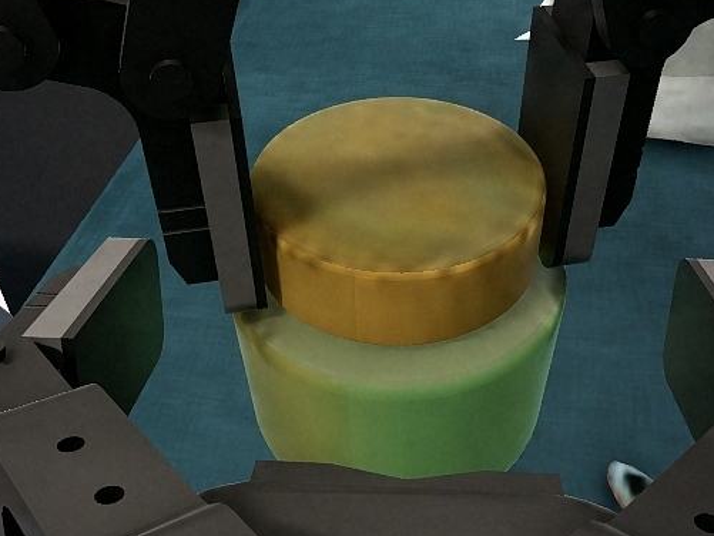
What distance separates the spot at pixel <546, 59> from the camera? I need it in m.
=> 0.134m
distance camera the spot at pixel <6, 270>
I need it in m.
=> 0.641m
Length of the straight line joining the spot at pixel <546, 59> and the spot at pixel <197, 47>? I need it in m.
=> 0.055m
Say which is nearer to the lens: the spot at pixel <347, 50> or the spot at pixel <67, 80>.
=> the spot at pixel <67, 80>
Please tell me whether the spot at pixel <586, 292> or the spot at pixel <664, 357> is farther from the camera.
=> the spot at pixel <586, 292>
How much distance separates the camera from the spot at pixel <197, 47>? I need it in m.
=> 0.107m
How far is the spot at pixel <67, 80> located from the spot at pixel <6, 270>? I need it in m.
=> 0.570m
